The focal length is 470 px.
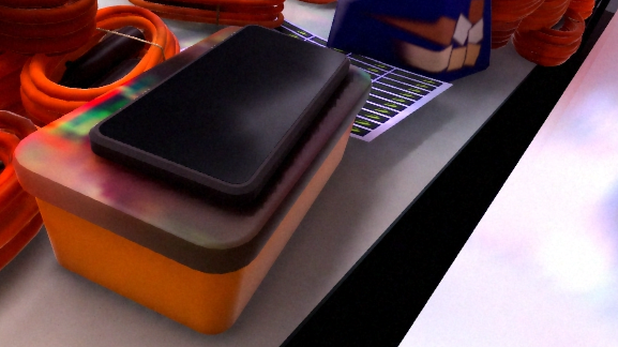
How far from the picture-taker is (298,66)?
260 mm

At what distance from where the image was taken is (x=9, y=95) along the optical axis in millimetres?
284

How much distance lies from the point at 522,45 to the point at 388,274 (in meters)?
0.82

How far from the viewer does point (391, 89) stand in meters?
0.39

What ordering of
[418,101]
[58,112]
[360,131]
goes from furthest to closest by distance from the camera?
[418,101], [360,131], [58,112]

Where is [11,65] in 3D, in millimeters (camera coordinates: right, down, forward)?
(-172, -62, 282)

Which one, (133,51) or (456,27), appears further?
(456,27)

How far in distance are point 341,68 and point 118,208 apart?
0.15 metres

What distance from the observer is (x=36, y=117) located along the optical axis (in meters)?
0.27

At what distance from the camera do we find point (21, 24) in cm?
26.6

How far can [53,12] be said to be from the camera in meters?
0.27

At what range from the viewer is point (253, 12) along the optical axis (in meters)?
0.45

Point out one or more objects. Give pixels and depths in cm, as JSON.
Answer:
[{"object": "black phone", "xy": [192, 126], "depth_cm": 20.0}]

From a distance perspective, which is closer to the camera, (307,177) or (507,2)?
(307,177)

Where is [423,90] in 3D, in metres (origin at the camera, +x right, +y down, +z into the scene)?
(0.096, -0.069, 0.386)

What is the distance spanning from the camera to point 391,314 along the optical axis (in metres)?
1.15

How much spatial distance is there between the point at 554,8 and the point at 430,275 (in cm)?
89.2

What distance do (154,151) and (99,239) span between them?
0.147 ft
